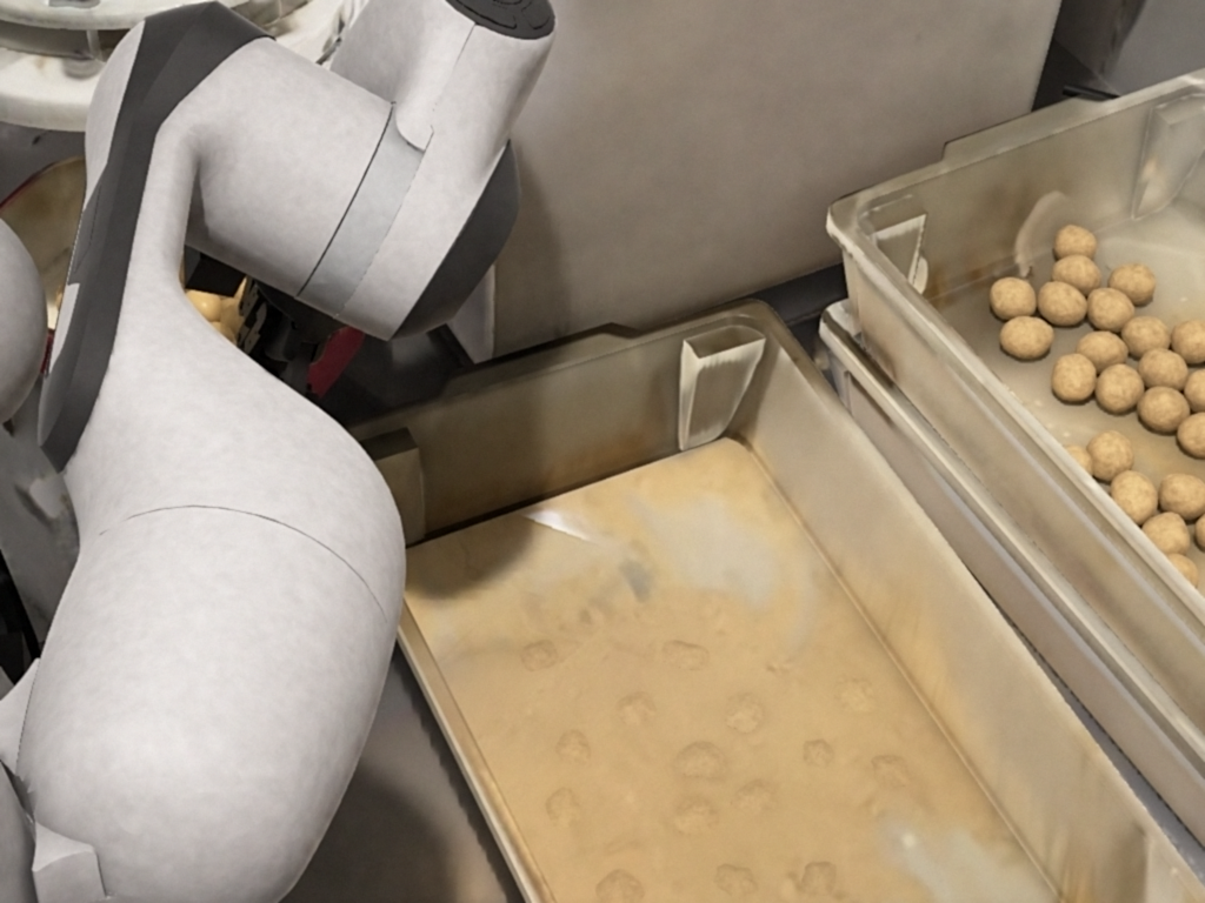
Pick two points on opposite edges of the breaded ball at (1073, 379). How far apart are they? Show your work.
True span: about 2.9 cm
Endpoints: (1073, 354), (1073, 400)
Span in the image = 400 - 354 = 46 px
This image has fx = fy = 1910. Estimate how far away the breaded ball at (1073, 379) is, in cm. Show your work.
Depth = focal length * true span / span in the image = 1910 * 2.9 / 46 = 120.4 cm
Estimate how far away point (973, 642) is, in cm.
103.9
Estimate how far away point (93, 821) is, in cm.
54.9
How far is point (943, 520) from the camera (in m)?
1.169
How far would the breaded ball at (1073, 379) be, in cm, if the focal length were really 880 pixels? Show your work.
Depth = focal length * true span / span in the image = 880 * 2.9 / 46 = 55.5 cm
